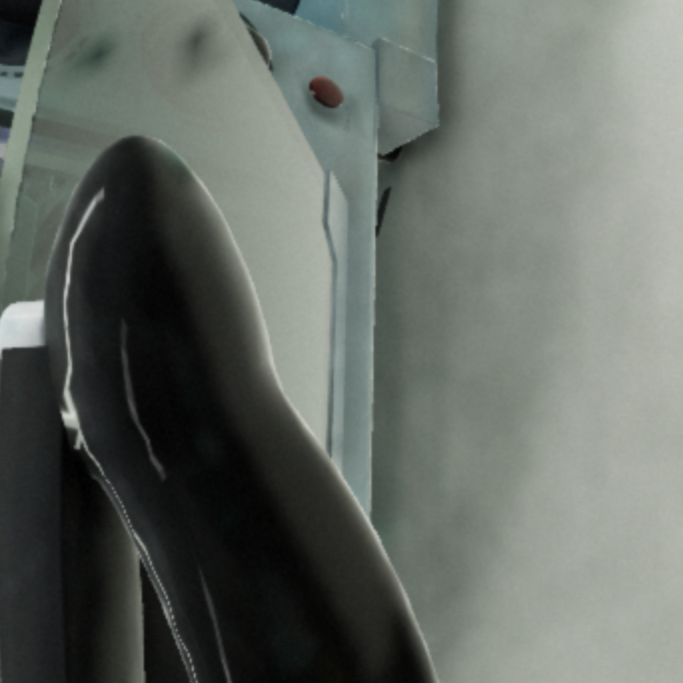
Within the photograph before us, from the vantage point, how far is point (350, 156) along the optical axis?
220 mm

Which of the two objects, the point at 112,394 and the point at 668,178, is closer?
the point at 112,394

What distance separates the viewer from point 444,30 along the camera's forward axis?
0.258 metres

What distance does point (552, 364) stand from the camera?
0.196 m

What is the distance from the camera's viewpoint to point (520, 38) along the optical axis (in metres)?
0.225

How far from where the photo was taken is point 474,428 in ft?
0.712

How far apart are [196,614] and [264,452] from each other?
13 mm

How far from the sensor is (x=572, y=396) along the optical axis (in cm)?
18.9

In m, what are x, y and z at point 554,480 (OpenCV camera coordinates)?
(0.055, 0.036, 0.189)

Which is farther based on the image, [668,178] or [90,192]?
[668,178]

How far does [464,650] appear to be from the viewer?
20.5cm

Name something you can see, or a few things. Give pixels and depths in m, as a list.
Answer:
- light blue toy appliance [52, 64]: 0.072 m

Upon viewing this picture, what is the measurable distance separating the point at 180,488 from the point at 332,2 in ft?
0.742

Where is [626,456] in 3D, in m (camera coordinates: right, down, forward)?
(0.068, 0.027, 0.172)

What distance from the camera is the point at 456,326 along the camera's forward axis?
9.07 inches

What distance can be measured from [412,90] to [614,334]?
0.108 m

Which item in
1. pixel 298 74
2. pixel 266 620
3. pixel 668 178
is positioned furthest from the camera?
pixel 298 74

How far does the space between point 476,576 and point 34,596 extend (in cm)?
17.2
